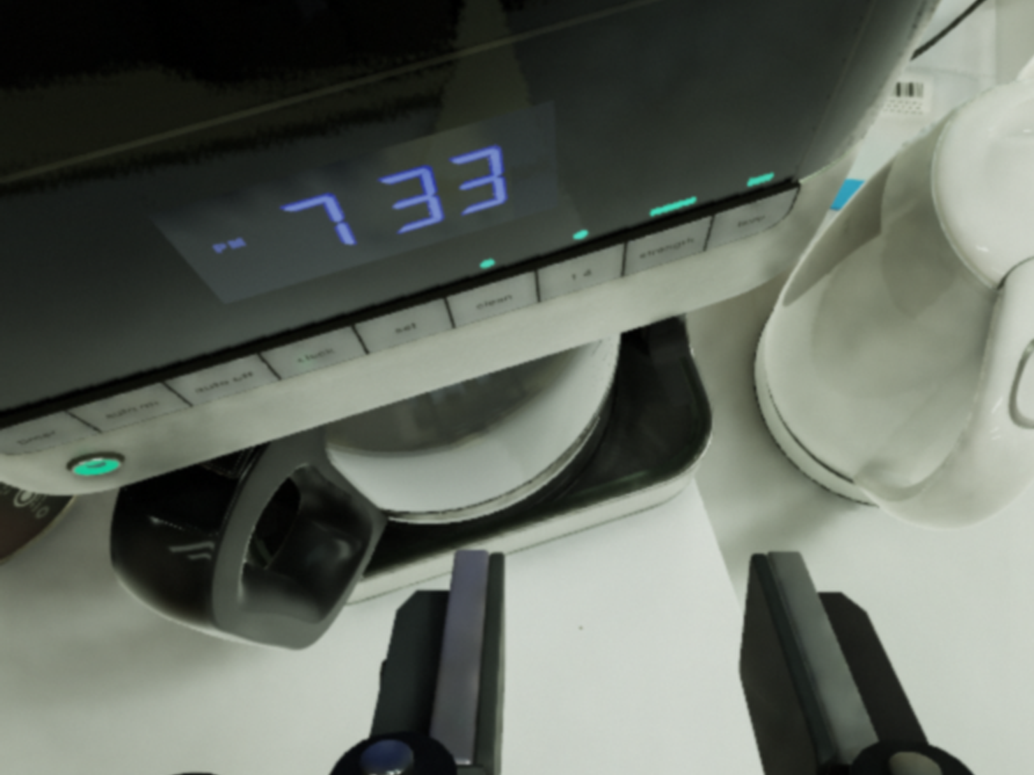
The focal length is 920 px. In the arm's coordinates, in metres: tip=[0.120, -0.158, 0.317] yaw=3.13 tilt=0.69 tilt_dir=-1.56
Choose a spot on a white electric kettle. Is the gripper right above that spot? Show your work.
White electric kettle: at (946, 301)
Going straight down, the gripper lands at: (590, 668)
Gap right in the image ≈ 0.142 m
Gap up in the image ≈ 0.140 m
Image right, in the arm's axes = (cos(yaw), sin(yaw)) = (cos(3.13), sin(3.13)) = (-1.000, 0.012)
Image up, in the arm's axes = (-sin(yaw), cos(yaw)) = (-0.012, -1.000)
Move = gap right × image right + gap up × image up = 0.142 × (-1.000, 0.012) + 0.140 × (-0.012, -1.000) = (-0.144, -0.138) m
New position = tip + move = (0.120, -0.158) + (-0.144, -0.138) = (-0.024, -0.296) m
Length of the move = √((-0.144)² + (-0.138)²) = 0.199 m
Lined up (within 0.02 m)? 0.199 ≥ 0.02, so no
